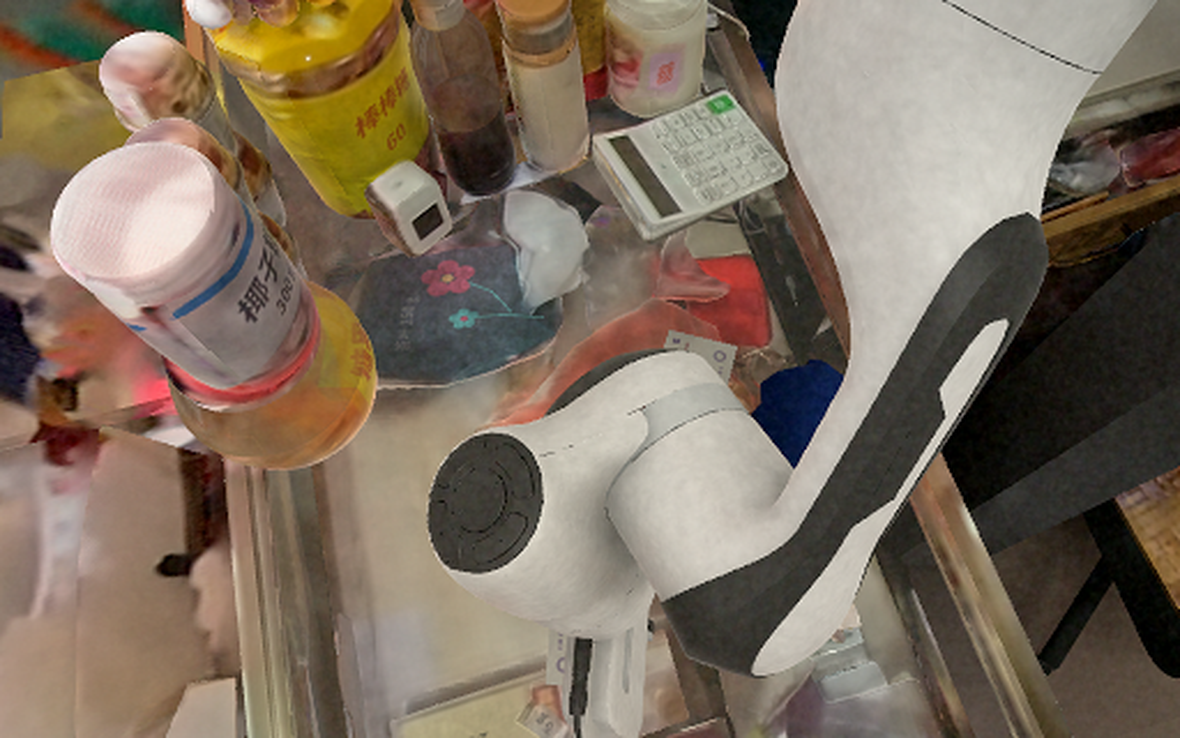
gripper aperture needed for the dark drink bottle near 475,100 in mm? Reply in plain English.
The width across the dark drink bottle near 475,100 works out to 63 millimeters.
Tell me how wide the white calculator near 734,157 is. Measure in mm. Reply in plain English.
The real width of the white calculator near 734,157 is roughly 161 millimeters.
